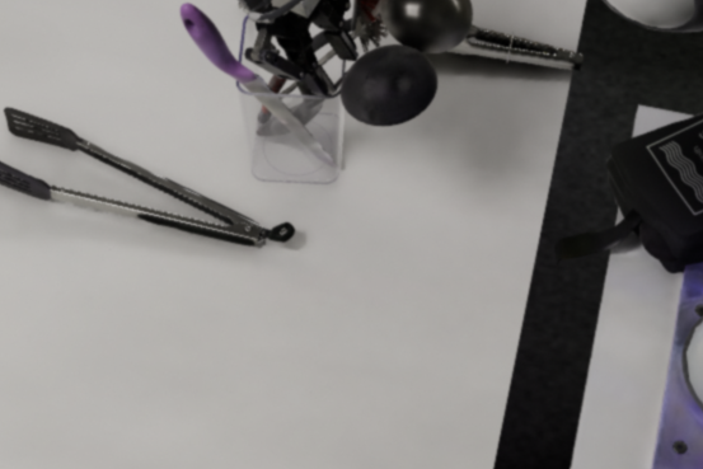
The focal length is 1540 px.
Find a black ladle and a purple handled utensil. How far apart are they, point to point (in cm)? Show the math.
Black ladle: at (371, 87), depth ≈ 139.9 cm
Purple handled utensil: at (216, 45), depth ≈ 142.6 cm
Offset across the image ≈ 15.0 cm
Depth offset = 142.6 − 139.9 = 2.7 cm
Straight-line distance = √(offset across the image² + depth offset²) = √(15.0² + 2.7²) = 15.2 cm
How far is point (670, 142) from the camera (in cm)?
157.4
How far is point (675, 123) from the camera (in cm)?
158.6
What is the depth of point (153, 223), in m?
1.608
